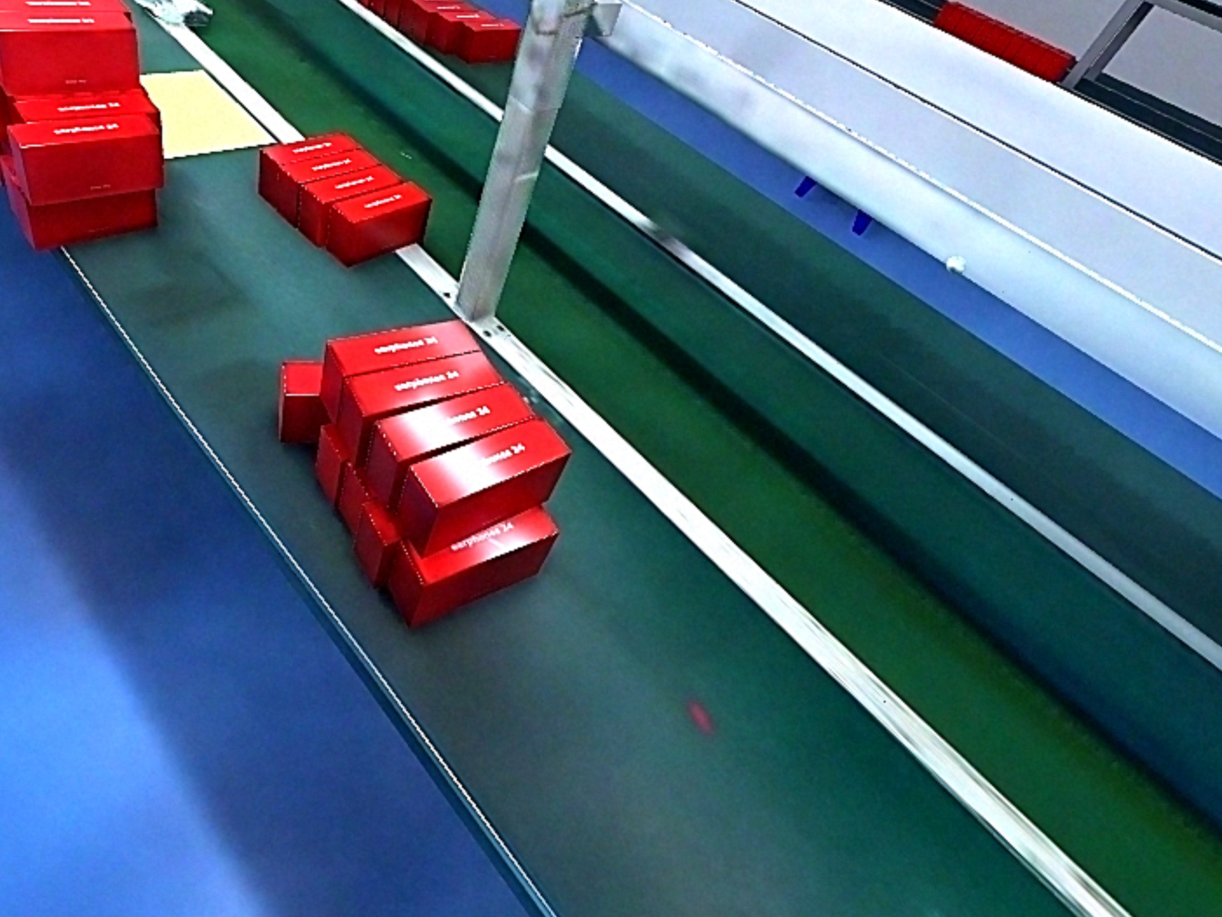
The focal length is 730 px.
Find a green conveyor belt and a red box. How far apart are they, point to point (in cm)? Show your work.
Green conveyor belt: at (842, 515), depth ≈ 78.6 cm
Red box: at (363, 217), depth ≈ 82.7 cm
Difference across the image ≈ 61.7 cm
Depth difference = 82.7 - 78.6 = 4.1 cm
Straight-line distance = sqrt(difference across the image^2 + depth difference^2) = sqrt(61.7^2 + 4.1^2) = 61.8 cm
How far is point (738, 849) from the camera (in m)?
0.508
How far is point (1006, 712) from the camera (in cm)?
65.8
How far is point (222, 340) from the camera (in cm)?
72.3
